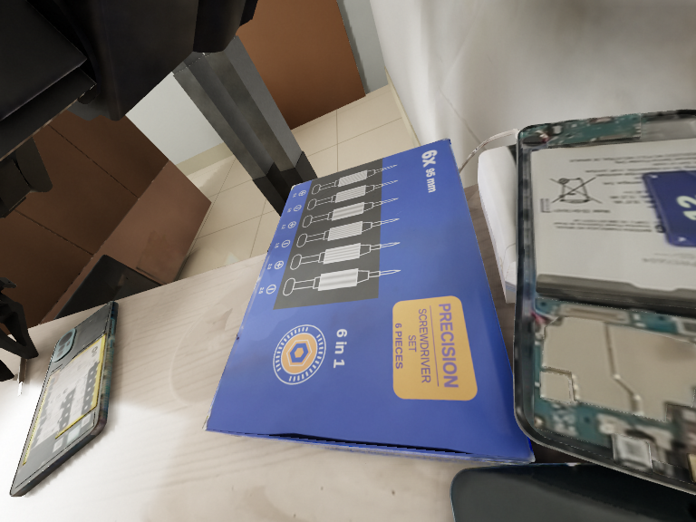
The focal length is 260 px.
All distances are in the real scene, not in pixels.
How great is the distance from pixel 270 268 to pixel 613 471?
0.197 meters

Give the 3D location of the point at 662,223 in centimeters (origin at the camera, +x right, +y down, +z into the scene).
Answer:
(11.4, -1.4, 9.5)

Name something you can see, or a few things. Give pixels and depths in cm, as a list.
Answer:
- opened smartphone [87, 350]: 26.5 cm
- white block [492, 169]: 15.1 cm
- blue screwdriver set box [354, 333]: 14.1 cm

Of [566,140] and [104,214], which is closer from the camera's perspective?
[566,140]

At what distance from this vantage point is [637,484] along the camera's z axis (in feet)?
0.277

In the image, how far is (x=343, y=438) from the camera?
0.371ft

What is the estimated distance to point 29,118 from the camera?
0.306 feet

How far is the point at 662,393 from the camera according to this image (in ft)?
0.231

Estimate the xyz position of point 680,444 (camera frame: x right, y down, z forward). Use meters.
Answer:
(0.082, 0.045, 0.065)

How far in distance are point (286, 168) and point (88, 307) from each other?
44.68 inches

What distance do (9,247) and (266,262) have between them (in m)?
1.568

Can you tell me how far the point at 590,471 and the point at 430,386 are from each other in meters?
0.056

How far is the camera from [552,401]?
7.7 cm

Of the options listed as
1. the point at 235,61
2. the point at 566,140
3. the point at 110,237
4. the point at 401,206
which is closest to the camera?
the point at 566,140

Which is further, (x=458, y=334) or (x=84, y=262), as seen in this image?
(x=84, y=262)

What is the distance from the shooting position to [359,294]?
15.5 cm

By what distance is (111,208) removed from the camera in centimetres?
148.0

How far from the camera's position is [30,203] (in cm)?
116.4
